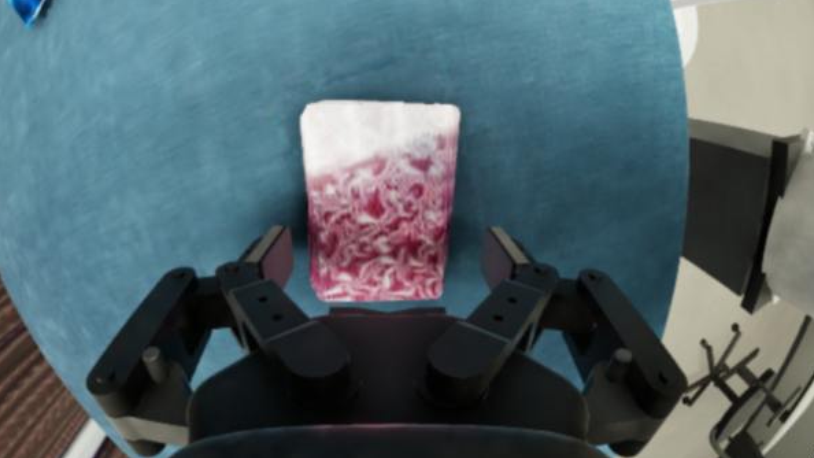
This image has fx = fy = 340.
With depth held fixed, what translation aligns the gripper with the point at (x=609, y=30) (centimetres)? Round it. The offset is 11 centimeters to the right and 11 centimeters up.
With depth held fixed, what translation aligns the gripper with the point at (x=95, y=169) (centimetres)? Round it. The offset is 17 centimeters to the left and 4 centimeters up.
Suppose you drive the end effector forward by 3 centimeters. Would you still come up short of the point at (x=609, y=30)? No
